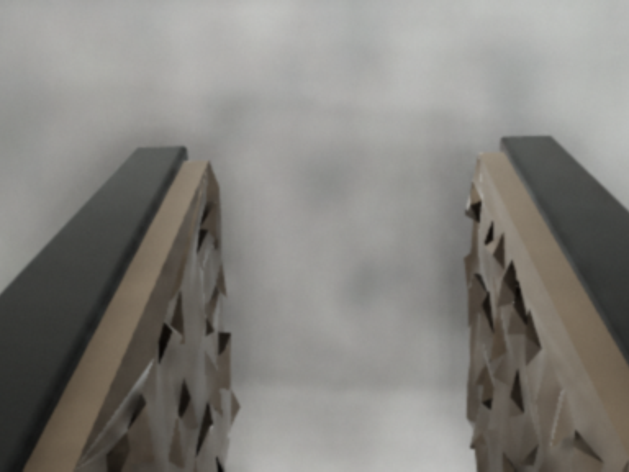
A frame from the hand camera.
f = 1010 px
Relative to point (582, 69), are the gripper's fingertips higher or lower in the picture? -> lower
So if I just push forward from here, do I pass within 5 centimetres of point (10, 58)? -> yes
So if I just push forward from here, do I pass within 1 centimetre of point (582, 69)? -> no
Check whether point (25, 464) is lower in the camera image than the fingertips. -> yes
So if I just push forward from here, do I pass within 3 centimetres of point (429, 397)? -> yes
